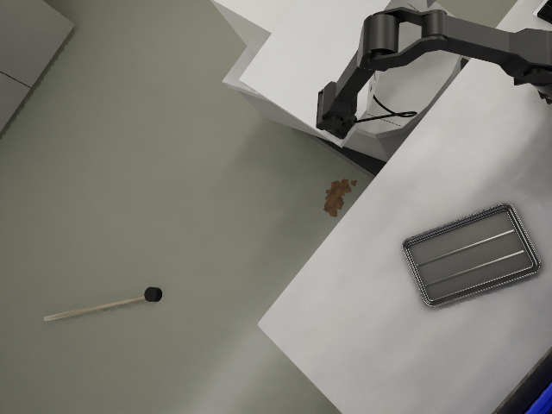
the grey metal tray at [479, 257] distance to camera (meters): 0.97
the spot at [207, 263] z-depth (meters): 2.17
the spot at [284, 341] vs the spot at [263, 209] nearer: spot at [284, 341]
